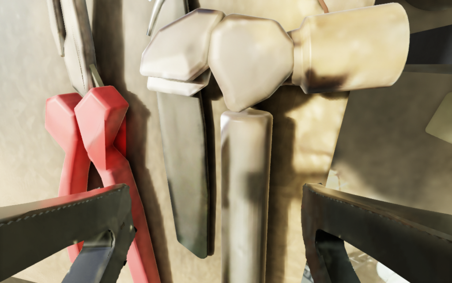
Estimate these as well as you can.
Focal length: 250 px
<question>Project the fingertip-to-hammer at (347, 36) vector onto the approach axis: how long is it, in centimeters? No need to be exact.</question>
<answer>3</answer>
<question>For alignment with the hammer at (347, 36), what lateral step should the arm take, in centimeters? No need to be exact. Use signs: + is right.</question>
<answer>4</answer>
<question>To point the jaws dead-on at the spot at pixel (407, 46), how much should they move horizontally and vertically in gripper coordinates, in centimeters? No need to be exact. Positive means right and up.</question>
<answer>[6, 4]</answer>
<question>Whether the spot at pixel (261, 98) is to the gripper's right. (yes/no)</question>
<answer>yes</answer>
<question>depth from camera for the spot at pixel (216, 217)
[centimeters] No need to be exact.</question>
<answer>15</answer>
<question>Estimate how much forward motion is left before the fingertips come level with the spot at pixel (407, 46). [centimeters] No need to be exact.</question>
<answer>2</answer>
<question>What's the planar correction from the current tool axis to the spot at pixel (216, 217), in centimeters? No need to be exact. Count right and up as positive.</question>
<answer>[0, -5]</answer>
